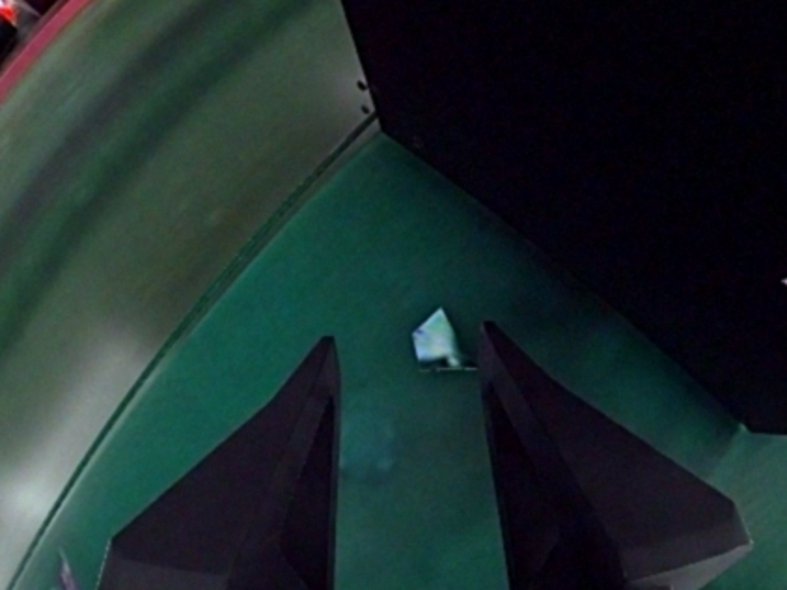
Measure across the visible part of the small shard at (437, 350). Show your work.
Physical span ~ 1.6 cm
Endpoints: (419, 363), (458, 338)
Span in the image = sqrt((458 - 419)**2 + (363 - 338)**2) = 46 px
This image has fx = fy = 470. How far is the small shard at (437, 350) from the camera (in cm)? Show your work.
Depth = focal length * physical span / span in the image = 470 * 1.6 / 46 = 16.3 cm
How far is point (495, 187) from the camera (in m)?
0.148
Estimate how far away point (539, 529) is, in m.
0.090
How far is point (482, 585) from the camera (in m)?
0.143
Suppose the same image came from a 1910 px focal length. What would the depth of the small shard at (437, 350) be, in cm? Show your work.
Depth = focal length * physical span / span in the image = 1910 * 1.6 / 46 = 66.4 cm
